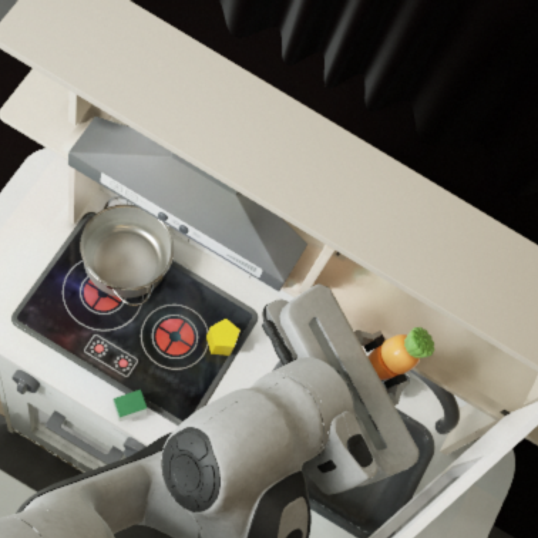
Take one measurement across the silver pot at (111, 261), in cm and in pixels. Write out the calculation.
True size ~ 12.0 cm
Edge pixels: (84, 227), (163, 275)
Apparent size = sqrt((163 - 84)**2 + (275 - 227)**2) = 92 px
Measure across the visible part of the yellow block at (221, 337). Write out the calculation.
True size ~ 4.8 cm
Edge pixels: (216, 354), (227, 320)
Apparent size = sqrt((227 - 216)**2 + (354 - 320)**2) = 36 px
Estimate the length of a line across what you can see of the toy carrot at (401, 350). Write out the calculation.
True size ~ 3.8 cm
Edge pixels: (394, 336), (411, 369)
Apparent size = sqrt((411 - 394)**2 + (369 - 336)**2) = 37 px
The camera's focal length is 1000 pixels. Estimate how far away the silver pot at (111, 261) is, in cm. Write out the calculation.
Depth = focal length * true size / apparent size = 1000 * 12.0 / 92 = 130.4 cm
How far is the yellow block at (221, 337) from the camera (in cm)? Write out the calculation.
Depth = focal length * true size / apparent size = 1000 * 4.8 / 36 = 133.3 cm
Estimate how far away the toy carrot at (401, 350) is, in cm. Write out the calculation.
Depth = focal length * true size / apparent size = 1000 * 3.8 / 37 = 102.7 cm
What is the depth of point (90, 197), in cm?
136.0
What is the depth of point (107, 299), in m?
1.33
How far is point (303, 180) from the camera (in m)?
0.99
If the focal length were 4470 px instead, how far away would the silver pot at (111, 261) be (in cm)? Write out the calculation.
Depth = focal length * true size / apparent size = 4470 * 12.0 / 92 = 583.0 cm
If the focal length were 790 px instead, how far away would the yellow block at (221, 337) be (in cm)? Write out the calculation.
Depth = focal length * true size / apparent size = 790 * 4.8 / 36 = 105.3 cm
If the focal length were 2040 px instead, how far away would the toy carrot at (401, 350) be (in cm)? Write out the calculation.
Depth = focal length * true size / apparent size = 2040 * 3.8 / 37 = 209.5 cm
